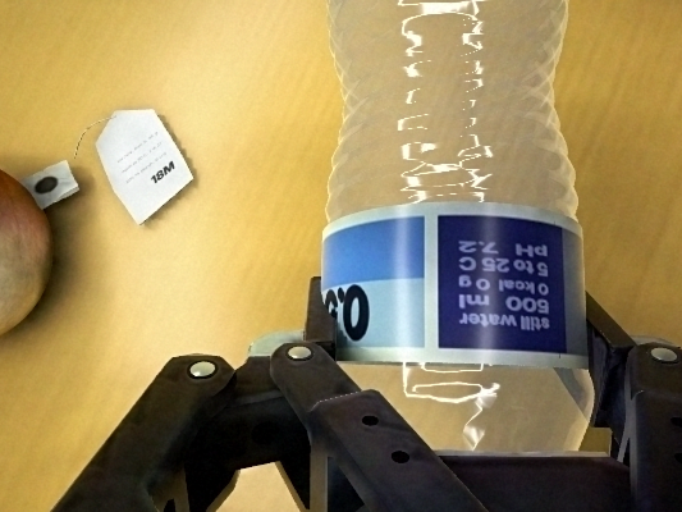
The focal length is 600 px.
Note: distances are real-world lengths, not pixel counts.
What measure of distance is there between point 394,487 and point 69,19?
29.5 centimetres

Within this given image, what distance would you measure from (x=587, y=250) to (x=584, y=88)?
63 millimetres

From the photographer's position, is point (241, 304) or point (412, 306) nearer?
point (412, 306)

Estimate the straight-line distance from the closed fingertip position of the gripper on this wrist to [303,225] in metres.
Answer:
0.089

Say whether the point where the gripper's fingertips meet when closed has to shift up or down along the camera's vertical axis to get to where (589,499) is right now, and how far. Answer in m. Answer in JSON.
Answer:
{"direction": "down", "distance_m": 0.023}

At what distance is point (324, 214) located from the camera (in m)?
0.243

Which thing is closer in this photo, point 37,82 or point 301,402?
point 301,402

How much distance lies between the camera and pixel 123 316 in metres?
0.254

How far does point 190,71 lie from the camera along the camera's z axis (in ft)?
0.893

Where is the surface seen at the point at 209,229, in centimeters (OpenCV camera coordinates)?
(-5.6, -1.1, 25.3)

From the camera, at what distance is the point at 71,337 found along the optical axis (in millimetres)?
257

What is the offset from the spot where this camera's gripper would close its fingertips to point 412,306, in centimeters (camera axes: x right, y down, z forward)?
(-1.3, -0.2, -4.7)

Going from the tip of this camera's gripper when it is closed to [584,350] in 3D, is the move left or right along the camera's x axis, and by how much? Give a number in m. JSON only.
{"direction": "right", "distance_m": 0.027}

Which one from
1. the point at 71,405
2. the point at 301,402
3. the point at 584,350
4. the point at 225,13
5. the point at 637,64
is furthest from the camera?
the point at 225,13

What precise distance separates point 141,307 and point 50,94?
4.69 inches

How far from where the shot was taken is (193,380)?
0.110 meters

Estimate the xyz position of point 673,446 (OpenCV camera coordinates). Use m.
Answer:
(0.049, 0.028, 0.088)

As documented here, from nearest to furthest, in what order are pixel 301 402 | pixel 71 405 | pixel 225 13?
pixel 301 402 → pixel 71 405 → pixel 225 13

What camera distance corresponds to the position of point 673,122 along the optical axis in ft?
0.723

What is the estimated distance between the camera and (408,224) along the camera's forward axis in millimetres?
127

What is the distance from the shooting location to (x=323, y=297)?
0.146m

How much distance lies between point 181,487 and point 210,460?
0.016m

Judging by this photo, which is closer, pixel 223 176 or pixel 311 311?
pixel 311 311

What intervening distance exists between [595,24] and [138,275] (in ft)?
0.693

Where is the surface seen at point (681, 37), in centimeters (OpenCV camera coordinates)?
(12.8, -8.2, 22.6)

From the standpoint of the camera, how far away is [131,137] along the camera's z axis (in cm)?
26.6

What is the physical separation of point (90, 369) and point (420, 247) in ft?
0.599
